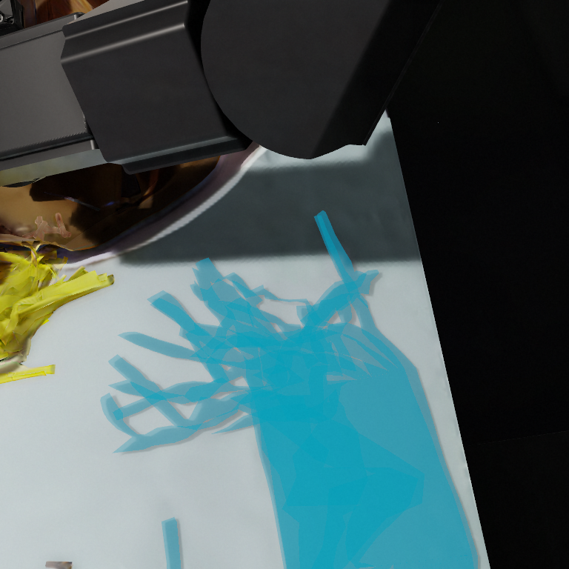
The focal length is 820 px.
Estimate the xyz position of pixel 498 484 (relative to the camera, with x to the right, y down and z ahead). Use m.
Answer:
(0.269, 0.251, 1.031)

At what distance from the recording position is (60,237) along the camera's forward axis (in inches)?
27.67

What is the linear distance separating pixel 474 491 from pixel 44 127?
766mm

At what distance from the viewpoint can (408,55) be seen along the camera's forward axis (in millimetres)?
387

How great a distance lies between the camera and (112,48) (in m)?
0.411

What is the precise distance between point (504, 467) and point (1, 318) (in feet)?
2.228

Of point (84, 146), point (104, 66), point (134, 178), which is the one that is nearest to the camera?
point (104, 66)

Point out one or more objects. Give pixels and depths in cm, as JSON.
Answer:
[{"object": "blue fringed sheet", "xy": [360, 478], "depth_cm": 52.2}]

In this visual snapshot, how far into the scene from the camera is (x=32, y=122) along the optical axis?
46.1 cm

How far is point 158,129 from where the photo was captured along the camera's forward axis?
1.406 feet

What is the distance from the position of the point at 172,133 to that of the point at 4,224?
342 millimetres

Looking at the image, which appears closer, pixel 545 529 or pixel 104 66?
pixel 104 66

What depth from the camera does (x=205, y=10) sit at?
413 mm

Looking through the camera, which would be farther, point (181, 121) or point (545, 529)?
point (545, 529)

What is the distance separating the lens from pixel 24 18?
64.4 cm

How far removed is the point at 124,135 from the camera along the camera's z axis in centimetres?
43.7

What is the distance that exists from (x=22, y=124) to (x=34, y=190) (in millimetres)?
274

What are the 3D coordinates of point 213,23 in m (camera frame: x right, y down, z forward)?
(-0.034, -0.123, 0.388)
